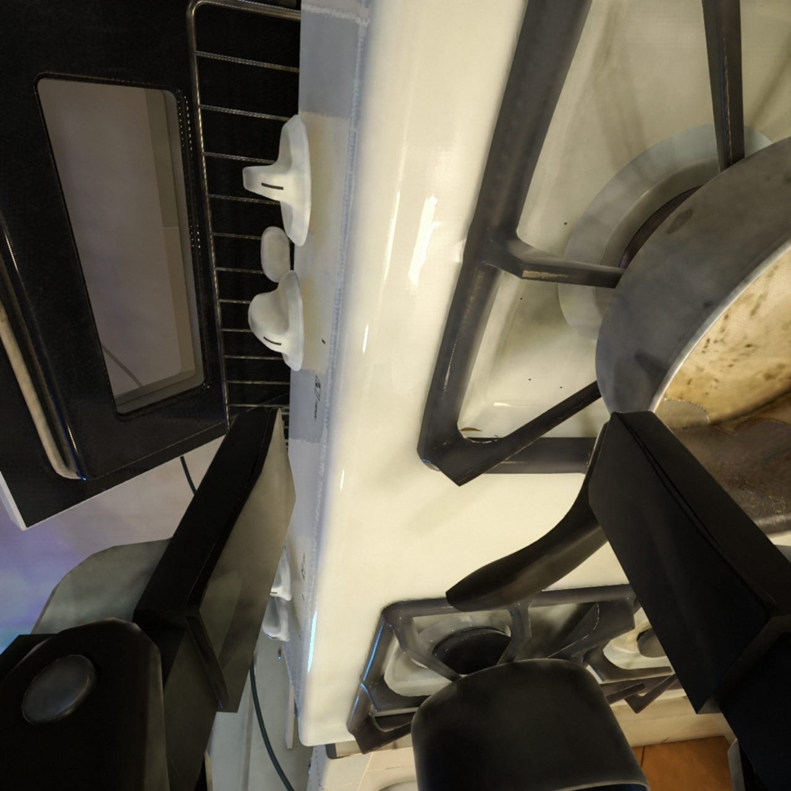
The stove knob at (295, 173) is located 162 millimeters from the end effector's fingertips.
I need to move sideways to line up with point (668, 372), and the move is 71 millimeters right.
Projected onto the approach axis, the distance from the fingertips to the burner grate at (530, 119) comes to 118 millimeters.
To reach the burner grate at (530, 119), the hand has to go right.
The gripper's remaining advance to be level with point (450, 776) is 66 millimeters.
The straight-line distance between the gripper tips and point (753, 437) is 220 millimeters.
Relative to the end effector, point (450, 776) falls on the right.
